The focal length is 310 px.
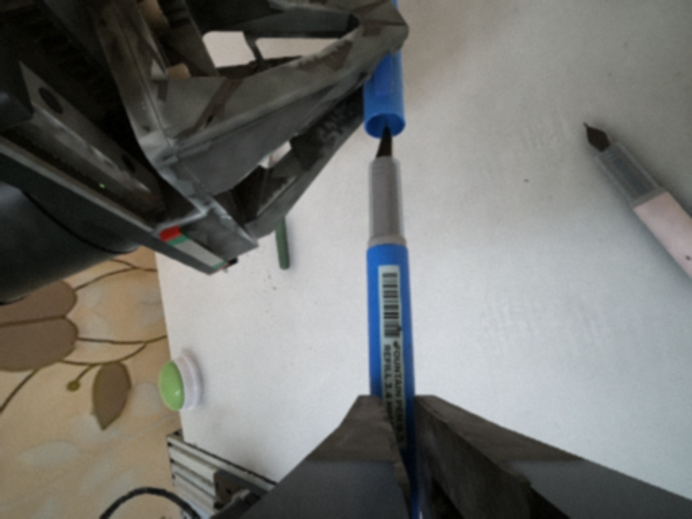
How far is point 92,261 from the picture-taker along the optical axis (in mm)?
92

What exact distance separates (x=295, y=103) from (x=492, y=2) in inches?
6.87

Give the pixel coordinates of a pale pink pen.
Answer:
(665, 223)

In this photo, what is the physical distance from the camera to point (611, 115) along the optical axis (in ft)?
0.47

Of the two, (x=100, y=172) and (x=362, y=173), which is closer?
(x=100, y=172)

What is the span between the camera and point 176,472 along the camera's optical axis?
1.861ft

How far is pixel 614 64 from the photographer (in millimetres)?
143

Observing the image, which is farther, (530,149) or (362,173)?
(362,173)

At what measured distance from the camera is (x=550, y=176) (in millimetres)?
162

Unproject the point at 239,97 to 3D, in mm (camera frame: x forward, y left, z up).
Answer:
(69, 24, 36)

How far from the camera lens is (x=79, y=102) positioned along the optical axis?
3.05 inches

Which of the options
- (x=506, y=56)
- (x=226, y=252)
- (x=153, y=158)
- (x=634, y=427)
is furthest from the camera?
(x=506, y=56)

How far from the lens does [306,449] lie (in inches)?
12.34

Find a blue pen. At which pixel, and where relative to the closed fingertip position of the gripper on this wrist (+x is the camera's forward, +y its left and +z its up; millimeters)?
(392, 373), offset (-5, 1, 14)

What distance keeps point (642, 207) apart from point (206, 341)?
0.48 metres

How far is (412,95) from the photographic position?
21.1 centimetres

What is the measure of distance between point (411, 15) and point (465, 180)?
12.0 centimetres

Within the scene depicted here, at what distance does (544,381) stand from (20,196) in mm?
224

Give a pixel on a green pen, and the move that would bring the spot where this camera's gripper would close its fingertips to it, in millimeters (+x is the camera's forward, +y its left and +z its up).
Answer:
(281, 241), offset (222, 76, 60)

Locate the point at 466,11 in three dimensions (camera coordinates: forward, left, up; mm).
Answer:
(184, -72, 148)
